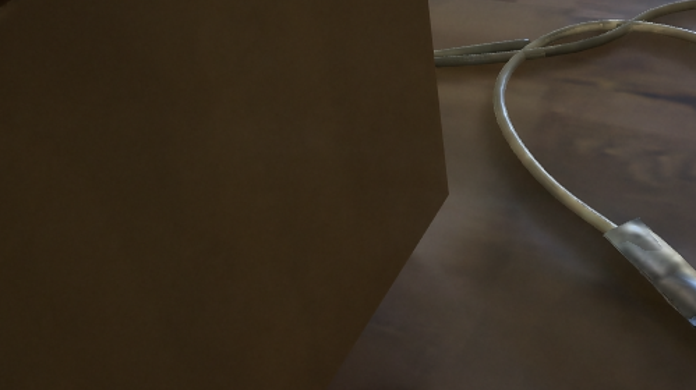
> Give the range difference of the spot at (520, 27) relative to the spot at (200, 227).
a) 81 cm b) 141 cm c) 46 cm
c
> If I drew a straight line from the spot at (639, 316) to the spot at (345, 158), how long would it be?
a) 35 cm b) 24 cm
b
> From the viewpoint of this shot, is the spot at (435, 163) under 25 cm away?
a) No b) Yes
a
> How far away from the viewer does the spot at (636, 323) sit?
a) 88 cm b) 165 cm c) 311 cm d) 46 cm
d
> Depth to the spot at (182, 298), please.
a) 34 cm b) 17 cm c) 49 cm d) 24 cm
d
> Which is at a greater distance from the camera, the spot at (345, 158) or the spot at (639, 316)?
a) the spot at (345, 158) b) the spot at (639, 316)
b
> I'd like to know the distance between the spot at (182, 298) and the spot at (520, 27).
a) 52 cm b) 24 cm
a
